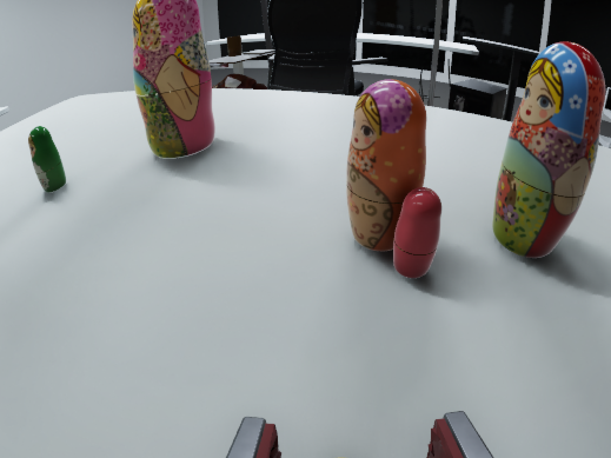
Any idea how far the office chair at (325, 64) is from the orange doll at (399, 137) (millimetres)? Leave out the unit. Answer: 1469
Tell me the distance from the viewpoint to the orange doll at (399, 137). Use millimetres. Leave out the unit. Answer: 140
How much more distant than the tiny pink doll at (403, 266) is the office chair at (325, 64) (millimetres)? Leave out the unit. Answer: 1255
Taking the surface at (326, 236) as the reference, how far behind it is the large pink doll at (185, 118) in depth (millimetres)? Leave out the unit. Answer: 85
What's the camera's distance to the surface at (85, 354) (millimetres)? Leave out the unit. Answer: 129
